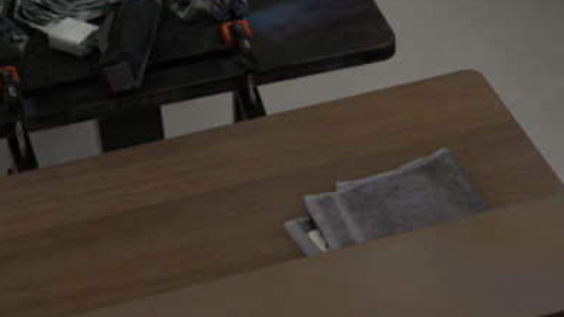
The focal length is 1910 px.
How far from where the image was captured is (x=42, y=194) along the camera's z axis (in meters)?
1.996

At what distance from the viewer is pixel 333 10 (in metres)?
2.239

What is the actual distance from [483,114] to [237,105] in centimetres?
32.6

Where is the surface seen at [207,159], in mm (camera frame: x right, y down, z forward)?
(-79, 1, 2027)

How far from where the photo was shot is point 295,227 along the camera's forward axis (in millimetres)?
1918

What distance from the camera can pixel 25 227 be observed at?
1952 mm

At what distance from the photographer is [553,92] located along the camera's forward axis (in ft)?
10.918

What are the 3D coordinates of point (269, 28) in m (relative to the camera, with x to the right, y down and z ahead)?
(-0.014, -0.150, 2.217)

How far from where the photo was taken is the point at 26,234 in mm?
1942

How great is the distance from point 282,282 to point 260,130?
16.96 inches

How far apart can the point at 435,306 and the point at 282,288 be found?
0.134m

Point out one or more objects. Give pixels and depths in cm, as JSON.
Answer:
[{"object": "white charger", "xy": [76, 42], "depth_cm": 215.7}]

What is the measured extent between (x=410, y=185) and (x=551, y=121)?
4.493 feet

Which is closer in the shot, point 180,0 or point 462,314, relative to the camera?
point 462,314

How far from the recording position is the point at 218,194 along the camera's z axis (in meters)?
1.977

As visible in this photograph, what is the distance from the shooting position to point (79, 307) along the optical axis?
184.6 cm

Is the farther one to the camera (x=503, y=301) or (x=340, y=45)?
(x=340, y=45)

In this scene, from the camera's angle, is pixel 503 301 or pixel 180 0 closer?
pixel 503 301
